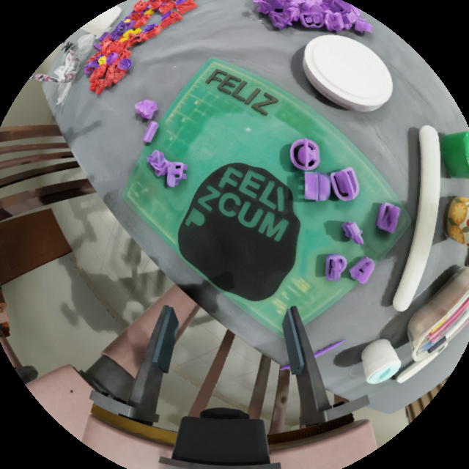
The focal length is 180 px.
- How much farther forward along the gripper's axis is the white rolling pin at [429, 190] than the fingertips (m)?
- 0.035 m
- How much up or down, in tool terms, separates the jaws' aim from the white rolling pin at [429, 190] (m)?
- up 0.099 m
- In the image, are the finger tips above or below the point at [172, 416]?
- above
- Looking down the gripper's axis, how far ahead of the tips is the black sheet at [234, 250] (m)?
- 0.085 m
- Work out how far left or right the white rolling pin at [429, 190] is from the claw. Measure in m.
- right 0.204 m
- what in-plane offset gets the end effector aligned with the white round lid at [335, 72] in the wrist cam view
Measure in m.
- right 0.101 m and up 0.196 m
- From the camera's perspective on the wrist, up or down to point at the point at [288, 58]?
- up
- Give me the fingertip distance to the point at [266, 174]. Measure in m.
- 0.129 m
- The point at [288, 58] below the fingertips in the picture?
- no
